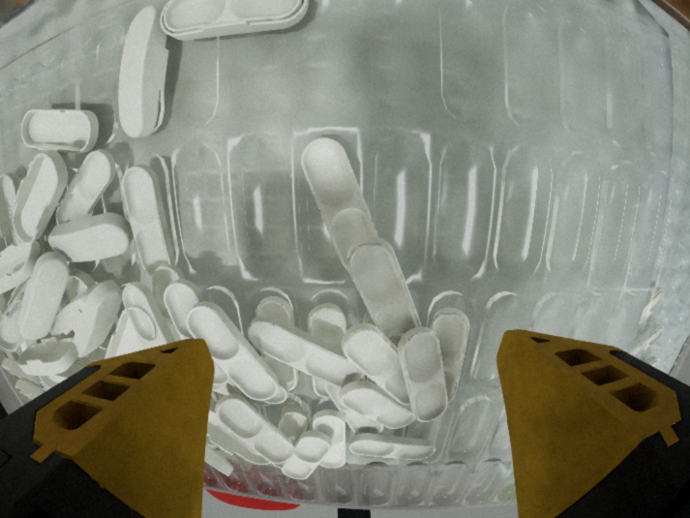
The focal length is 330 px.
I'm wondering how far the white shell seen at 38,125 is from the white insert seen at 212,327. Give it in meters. 0.170 metres
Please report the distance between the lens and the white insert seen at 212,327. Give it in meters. 0.145 metres
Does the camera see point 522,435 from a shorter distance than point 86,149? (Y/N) Y
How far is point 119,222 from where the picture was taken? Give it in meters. 0.139 metres
